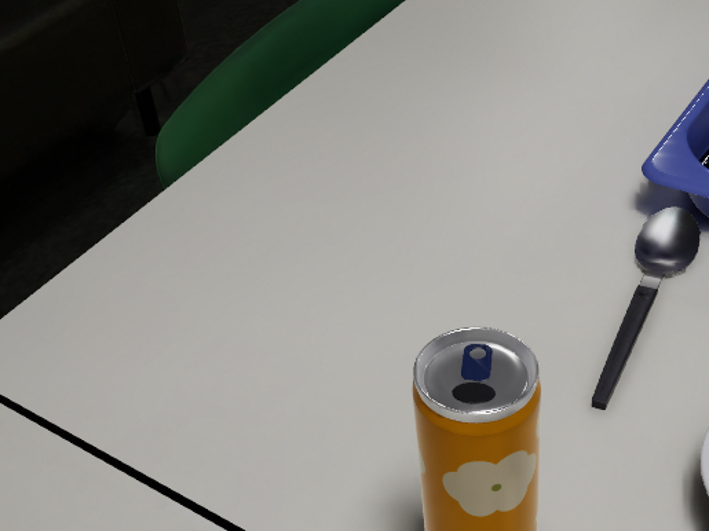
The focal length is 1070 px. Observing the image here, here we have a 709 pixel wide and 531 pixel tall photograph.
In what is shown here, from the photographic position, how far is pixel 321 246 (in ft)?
2.657

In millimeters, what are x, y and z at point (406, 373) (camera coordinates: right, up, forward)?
(34, -71, 698)

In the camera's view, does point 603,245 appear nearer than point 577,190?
Yes

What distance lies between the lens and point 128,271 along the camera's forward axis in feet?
2.658

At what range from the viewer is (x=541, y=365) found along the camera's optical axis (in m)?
0.692

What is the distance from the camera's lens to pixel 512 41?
102.1 centimetres

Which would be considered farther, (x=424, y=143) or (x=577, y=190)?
(x=424, y=143)

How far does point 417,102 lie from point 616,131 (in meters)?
0.175

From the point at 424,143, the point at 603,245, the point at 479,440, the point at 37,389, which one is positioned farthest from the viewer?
the point at 424,143

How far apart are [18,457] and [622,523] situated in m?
0.374

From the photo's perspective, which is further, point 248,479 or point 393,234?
point 393,234

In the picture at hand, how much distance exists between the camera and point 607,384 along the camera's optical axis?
66.2 cm

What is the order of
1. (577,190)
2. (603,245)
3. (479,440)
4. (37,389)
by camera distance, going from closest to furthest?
(479,440) → (37,389) → (603,245) → (577,190)

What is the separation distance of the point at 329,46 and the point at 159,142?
0.280 meters

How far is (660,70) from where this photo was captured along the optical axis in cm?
95.4

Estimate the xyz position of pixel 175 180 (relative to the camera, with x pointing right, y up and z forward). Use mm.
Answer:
(-156, 74, 932)

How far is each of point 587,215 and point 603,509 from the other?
0.272m

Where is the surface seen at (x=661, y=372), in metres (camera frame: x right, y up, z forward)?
(0.193, -0.067, 0.677)

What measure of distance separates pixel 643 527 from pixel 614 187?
0.318 meters

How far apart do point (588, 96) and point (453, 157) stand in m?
0.142

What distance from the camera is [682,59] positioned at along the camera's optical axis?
3.165 ft

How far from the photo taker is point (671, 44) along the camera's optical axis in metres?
0.987

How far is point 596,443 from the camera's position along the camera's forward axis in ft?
2.093
